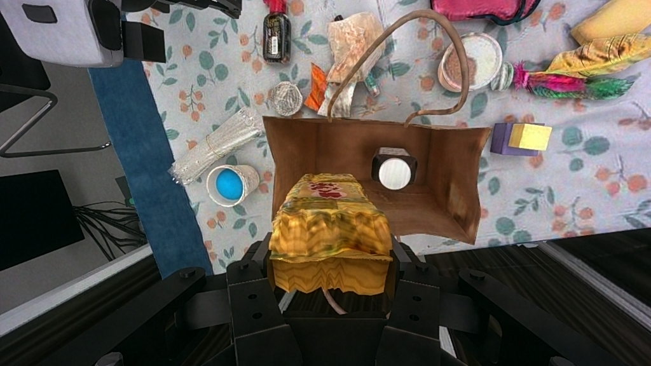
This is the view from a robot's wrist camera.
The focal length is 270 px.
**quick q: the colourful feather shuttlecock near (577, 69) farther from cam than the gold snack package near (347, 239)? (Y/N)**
Y

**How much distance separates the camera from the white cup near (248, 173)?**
512 millimeters

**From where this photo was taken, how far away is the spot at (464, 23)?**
439 millimeters

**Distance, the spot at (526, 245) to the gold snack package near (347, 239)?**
1214 millimeters

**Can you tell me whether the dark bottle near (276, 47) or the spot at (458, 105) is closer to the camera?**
The spot at (458, 105)

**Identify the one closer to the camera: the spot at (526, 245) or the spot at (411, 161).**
The spot at (411, 161)

